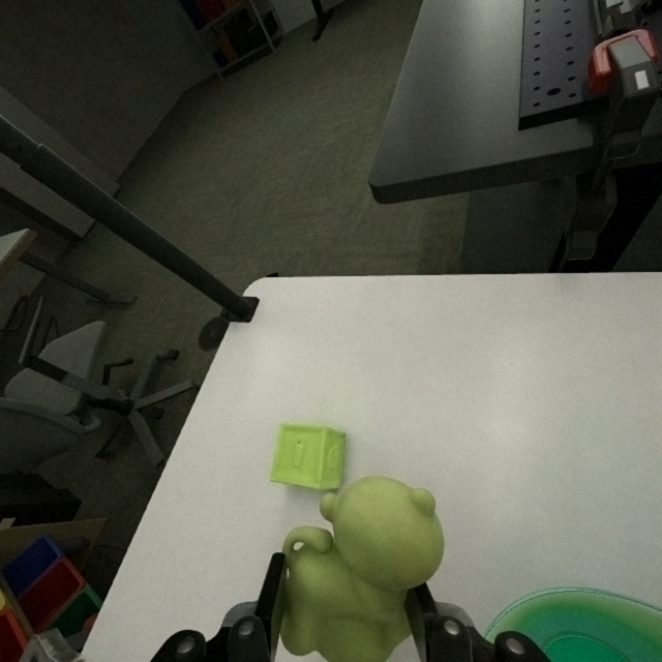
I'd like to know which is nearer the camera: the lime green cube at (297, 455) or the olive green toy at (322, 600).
the olive green toy
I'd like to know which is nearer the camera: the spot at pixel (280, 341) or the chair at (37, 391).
the spot at pixel (280, 341)
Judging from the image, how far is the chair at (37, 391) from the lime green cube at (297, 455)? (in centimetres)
166 centimetres
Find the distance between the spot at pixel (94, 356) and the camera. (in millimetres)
1251 millimetres
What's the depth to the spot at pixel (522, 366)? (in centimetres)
27 centimetres
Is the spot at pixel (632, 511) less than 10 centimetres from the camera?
no
